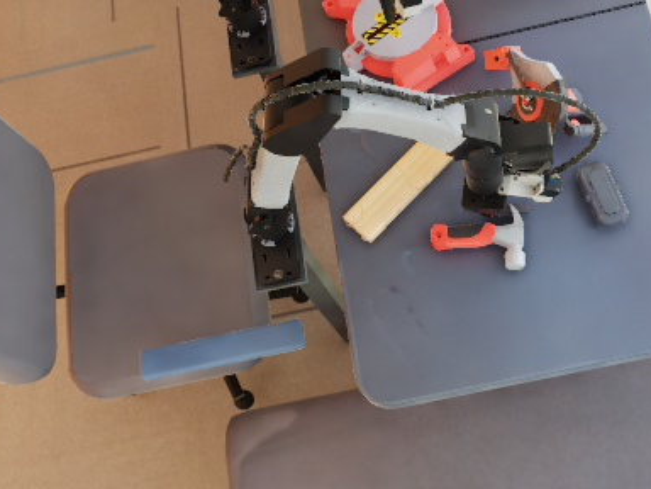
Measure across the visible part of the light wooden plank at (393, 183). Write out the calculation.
Actual size ≈ 6.6 cm
Opposite edges: (384, 174), (411, 201)
Size in pixels = √((411 - 384)² + (201 - 174)²) = 38 px
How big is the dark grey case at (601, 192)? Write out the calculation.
Actual size ≈ 11.2 cm
Opposite edges: (590, 163), (614, 225)
Size in pixels = √((614 - 590)² + (225 - 163)²) = 66 px
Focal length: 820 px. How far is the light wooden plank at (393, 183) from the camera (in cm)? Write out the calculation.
Distance from the camera = focal length · actual size / size in pixels = 820 · 6.6 / 38 = 142.4 cm
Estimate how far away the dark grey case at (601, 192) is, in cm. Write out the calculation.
Distance from the camera = focal length · actual size / size in pixels = 820 · 11.2 / 66 = 139.2 cm
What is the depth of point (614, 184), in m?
1.316
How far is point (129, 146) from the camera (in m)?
2.318
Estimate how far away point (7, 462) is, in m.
2.035
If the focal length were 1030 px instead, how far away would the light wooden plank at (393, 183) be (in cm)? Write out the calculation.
Distance from the camera = focal length · actual size / size in pixels = 1030 · 6.6 / 38 = 178.9 cm
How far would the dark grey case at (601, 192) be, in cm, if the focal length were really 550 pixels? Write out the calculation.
Distance from the camera = focal length · actual size / size in pixels = 550 · 11.2 / 66 = 93.3 cm
